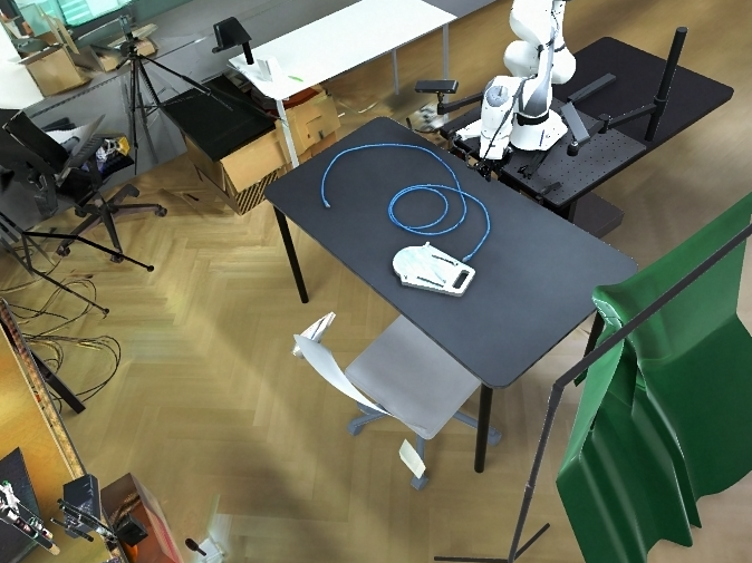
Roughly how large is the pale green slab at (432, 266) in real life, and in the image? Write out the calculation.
Real span ≈ 28.6 cm
Edges: (393, 258), (474, 276)
Apparent span = √((474 − 393)² + (276 − 258)²) = 83 px
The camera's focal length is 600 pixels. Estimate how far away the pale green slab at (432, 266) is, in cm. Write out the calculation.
Distance = focal length × real span ÷ apparent span = 600 × 28.6 ÷ 83 = 206.7 cm
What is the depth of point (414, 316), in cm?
200.2
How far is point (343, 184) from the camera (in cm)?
247.9
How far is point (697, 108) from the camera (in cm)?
241.0
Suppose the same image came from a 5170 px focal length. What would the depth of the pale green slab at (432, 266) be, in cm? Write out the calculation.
Distance = focal length × real span ÷ apparent span = 5170 × 28.6 ÷ 83 = 1781.5 cm
